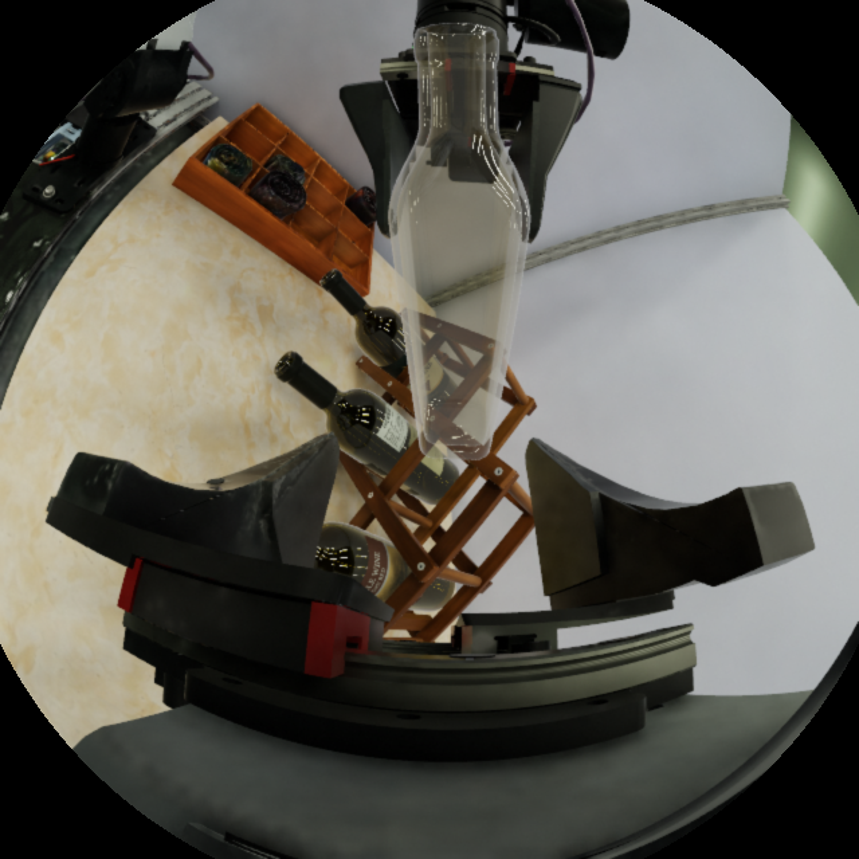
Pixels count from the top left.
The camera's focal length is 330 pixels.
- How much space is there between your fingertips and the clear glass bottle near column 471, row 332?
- approx. 4.8cm
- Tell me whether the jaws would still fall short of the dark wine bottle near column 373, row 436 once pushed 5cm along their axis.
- yes
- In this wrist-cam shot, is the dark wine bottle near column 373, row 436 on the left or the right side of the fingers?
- left
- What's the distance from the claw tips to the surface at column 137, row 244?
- approx. 36.8cm
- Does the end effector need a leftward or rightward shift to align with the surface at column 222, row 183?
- left
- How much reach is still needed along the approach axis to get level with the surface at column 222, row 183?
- approx. 30.1cm
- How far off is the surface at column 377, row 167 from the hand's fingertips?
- approx. 11.6cm
